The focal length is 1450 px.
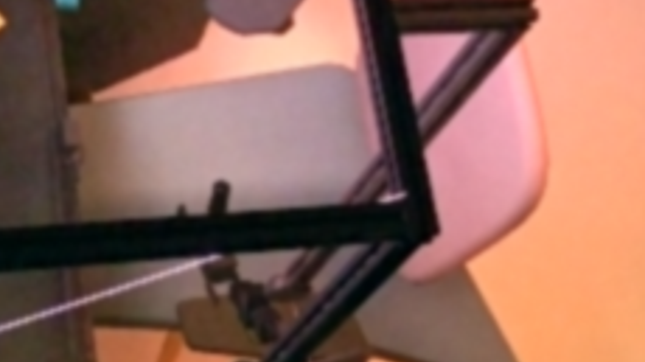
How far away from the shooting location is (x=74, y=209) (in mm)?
2179

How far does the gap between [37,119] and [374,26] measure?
4.551 feet

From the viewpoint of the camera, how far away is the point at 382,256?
2.978 ft

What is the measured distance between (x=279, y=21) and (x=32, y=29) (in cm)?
50.1

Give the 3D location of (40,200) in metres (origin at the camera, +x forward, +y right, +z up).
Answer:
(2.168, -0.424, -0.030)

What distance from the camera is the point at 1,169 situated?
2169 millimetres

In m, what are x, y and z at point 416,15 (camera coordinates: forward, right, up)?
(0.921, 0.059, 0.105)

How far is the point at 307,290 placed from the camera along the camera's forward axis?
4.850ft

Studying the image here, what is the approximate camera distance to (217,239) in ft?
2.718

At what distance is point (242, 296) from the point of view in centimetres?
191.8

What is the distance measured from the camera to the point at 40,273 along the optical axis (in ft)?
6.977

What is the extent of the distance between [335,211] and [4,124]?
4.702 feet

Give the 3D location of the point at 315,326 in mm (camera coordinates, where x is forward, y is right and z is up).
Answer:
(1048, -5, -105)

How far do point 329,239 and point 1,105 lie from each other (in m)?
1.449

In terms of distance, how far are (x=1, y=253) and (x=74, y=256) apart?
40 mm

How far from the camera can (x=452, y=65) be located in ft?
3.391

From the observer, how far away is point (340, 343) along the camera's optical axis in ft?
7.422
